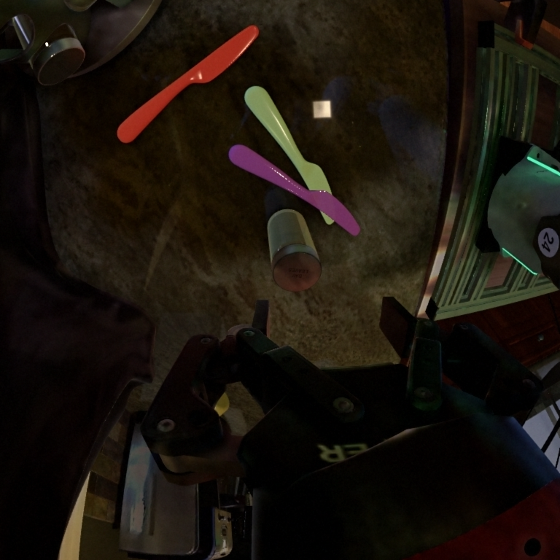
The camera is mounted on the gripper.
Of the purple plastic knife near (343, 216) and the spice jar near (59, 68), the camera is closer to the spice jar.
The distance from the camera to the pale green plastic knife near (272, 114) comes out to 9 inches.
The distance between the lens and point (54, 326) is 10 inches.
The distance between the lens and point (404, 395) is 3 inches.
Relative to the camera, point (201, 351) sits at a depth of 4 inches.
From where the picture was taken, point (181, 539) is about 13 inches away.
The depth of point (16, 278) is 10 inches.
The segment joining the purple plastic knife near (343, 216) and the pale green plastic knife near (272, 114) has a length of 5 inches.
